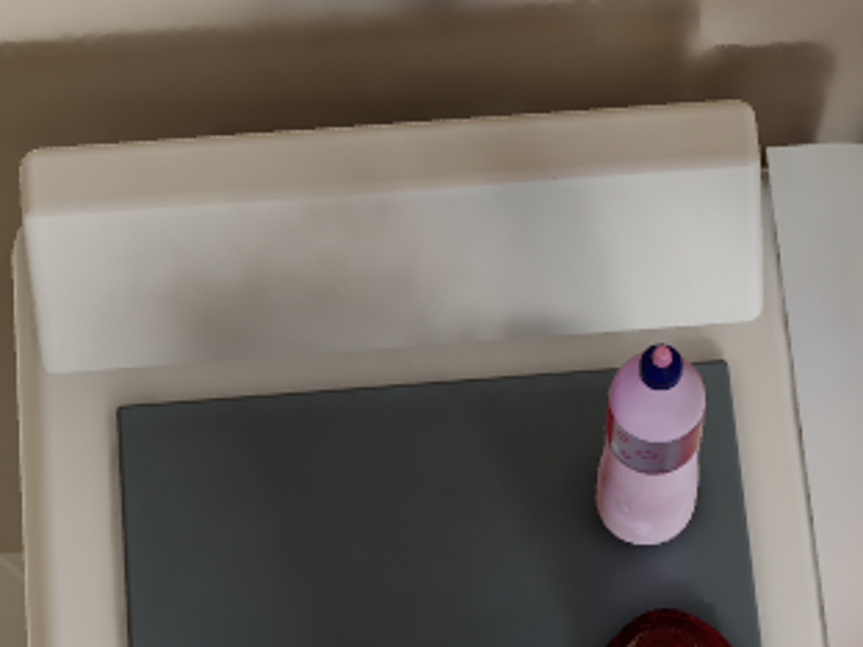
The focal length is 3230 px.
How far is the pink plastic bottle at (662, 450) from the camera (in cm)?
202.3
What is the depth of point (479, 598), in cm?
215.2
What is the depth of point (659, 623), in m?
2.143
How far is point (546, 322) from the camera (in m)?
2.223
